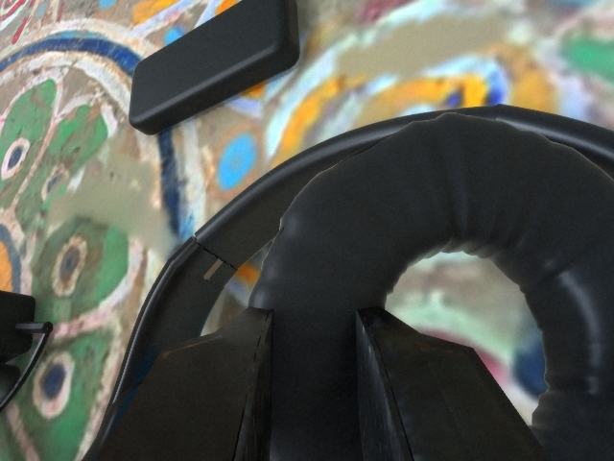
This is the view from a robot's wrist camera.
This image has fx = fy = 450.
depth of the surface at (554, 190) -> About 0.078 m
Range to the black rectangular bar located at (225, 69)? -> About 0.202 m
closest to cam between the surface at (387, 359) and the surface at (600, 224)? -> The surface at (387, 359)
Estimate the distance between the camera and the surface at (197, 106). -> About 0.219 m
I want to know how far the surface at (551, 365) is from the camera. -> About 0.082 m
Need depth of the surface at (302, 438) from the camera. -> About 0.067 m
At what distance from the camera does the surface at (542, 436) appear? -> About 0.072 m
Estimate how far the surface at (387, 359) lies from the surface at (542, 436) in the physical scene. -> About 0.040 m
